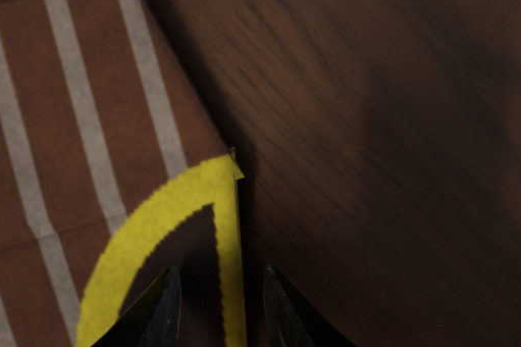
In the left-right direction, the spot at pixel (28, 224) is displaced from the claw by 68 millimeters left.
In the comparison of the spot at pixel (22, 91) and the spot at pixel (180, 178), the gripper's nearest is the spot at pixel (180, 178).
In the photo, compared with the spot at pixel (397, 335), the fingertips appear higher.
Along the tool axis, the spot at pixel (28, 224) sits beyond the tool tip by 10 millimeters.
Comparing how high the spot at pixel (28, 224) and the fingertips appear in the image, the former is higher.
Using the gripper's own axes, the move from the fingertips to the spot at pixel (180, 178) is 15 millimeters left, 31 millimeters up and 18 millimeters forward.
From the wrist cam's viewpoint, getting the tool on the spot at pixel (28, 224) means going up.
